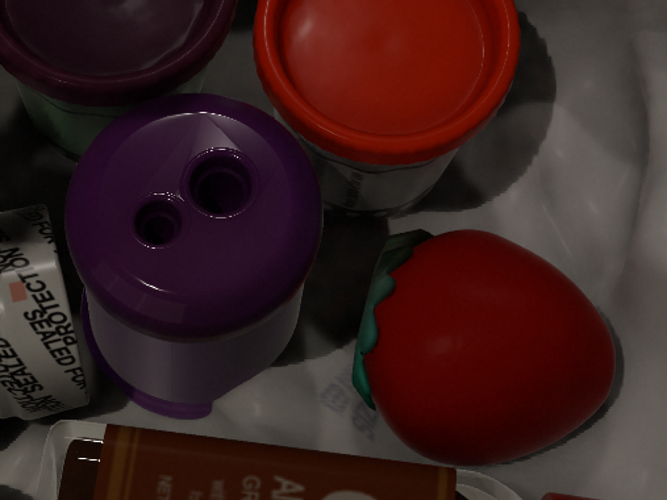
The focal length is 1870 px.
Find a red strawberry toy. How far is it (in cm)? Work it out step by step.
Position in the image: (454, 326)
Edges: (362, 321), (611, 384)
Size in pixels = sqrt((611 - 362)^2 + (384 - 321)^2) = 257 px
Real size ≈ 5.1 cm
Depth = focal length * real size / size in pixels = 1870 * 5.1 / 257 = 37.1 cm
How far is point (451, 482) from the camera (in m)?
0.336
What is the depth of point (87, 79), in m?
0.343
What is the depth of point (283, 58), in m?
0.359
